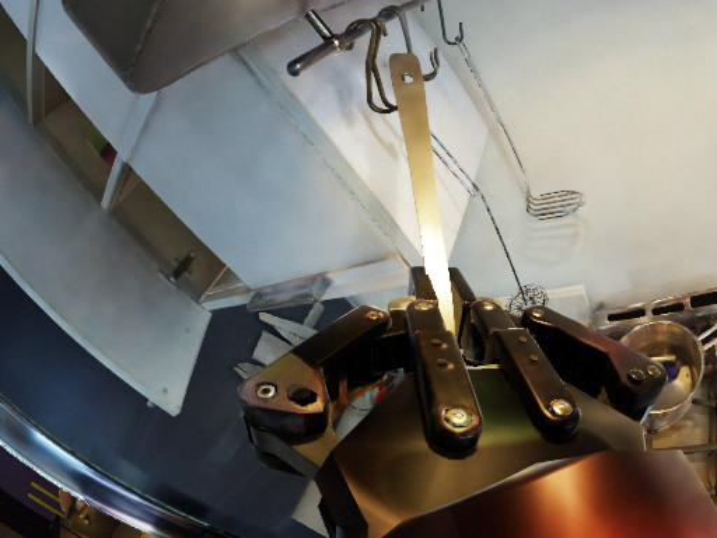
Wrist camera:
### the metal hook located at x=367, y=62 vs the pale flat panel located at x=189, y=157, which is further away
pale flat panel

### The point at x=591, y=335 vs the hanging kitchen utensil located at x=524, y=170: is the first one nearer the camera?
yes

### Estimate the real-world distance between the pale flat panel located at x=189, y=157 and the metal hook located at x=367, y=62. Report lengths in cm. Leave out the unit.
24.8

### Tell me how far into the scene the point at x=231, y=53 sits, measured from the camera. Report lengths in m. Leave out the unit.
0.242

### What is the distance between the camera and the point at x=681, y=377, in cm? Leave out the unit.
43.4

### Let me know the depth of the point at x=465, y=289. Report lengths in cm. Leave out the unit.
14.2

